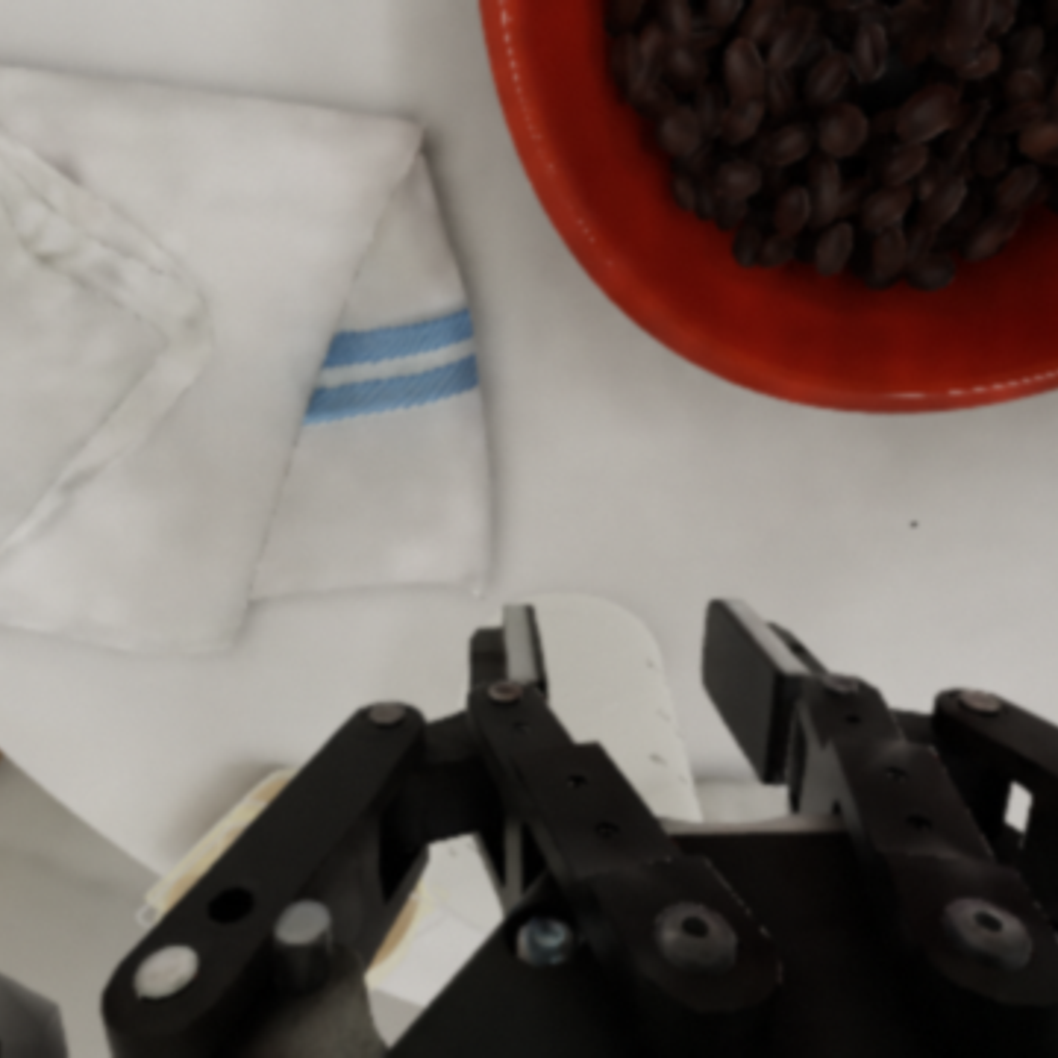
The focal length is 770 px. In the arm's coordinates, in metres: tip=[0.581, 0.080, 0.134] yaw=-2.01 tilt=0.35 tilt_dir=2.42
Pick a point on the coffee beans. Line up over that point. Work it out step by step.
Coffee beans: at (877, 66)
Spot straight below the gripper: (600, 454)
Offset right in the picture: about 0.041 m
Offset up in the picture: about 0.103 m
Picture right, in the arm's axes = (cos(yaw), sin(yaw)) = (cos(-2.01), sin(-2.01)) = (-0.425, -0.905)
Picture up, in the arm's axes = (-sin(yaw), cos(yaw)) = (0.905, -0.425)
Move = offset right * picture right + offset up * picture up = 0.041 * (-0.425, -0.905) + 0.103 * (0.905, -0.425) = (0.076, -0.081) m
Target = tip + move = (0.581, 0.080) + (0.076, -0.081) = (0.657, -0.001) m
Distance to move = sqrt(0.076^2 + (-0.081)^2) = 0.111 m
Lined up already (within 0.02 m)? 0.111 >= 0.02, so no
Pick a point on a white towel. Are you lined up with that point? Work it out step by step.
White towel: at (54, 360)
Spot straight below the gripper: (600, 454)
Offset right in the picture: about -0.157 m
Offset up in the picture: about 0.028 m
Picture right, in the arm's axes = (cos(yaw), sin(yaw)) = (cos(-2.01), sin(-2.01)) = (-0.425, -0.905)
Picture up, in the arm's axes = (-sin(yaw), cos(yaw)) = (0.905, -0.425)
Move = offset right * picture right + offset up * picture up = -0.157 * (-0.425, -0.905) + 0.028 * (0.905, -0.425) = (0.092, 0.130) m
Target = tip + move = (0.581, 0.080) + (0.092, 0.130) = (0.673, 0.210) m
Distance to move = sqrt(0.092^2 + 0.130^2) = 0.159 m
Lined up (within 0.02 m)? 0.159 >= 0.02, so no
